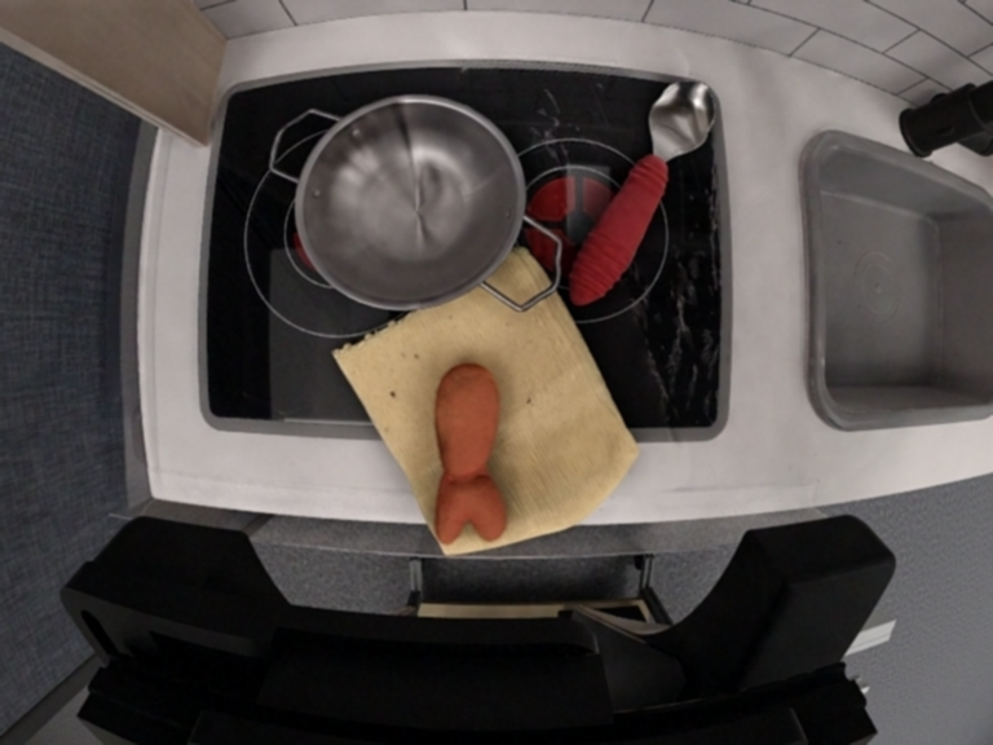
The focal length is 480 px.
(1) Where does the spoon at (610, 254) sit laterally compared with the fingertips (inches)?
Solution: 2.0 to the right
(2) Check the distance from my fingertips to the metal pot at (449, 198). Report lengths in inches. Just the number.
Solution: 7.1
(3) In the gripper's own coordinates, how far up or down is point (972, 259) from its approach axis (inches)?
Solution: 5.1 up
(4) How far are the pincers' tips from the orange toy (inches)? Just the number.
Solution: 2.8
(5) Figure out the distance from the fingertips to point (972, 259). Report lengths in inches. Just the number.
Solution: 17.6
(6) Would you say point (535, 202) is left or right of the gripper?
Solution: right
